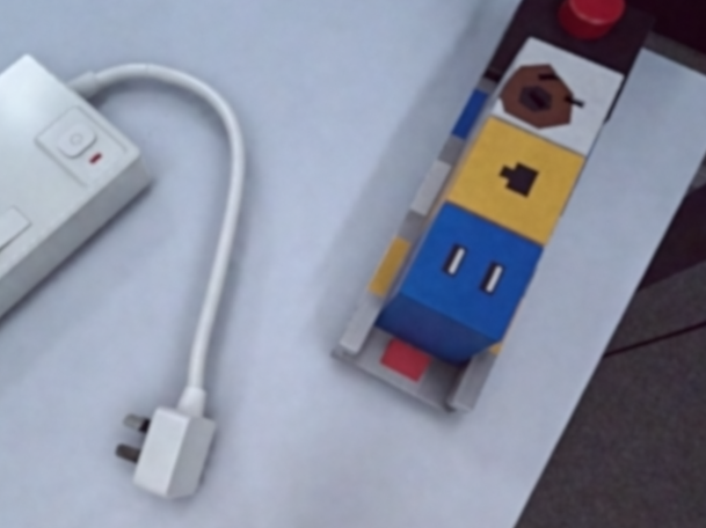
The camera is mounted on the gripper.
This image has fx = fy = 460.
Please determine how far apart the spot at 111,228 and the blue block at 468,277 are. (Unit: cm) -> 17.8 cm
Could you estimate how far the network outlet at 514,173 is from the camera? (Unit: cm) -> 22.8 cm
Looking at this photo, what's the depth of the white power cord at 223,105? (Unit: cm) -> 25.5 cm
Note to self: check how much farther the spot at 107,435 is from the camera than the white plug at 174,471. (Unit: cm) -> 3.1 cm
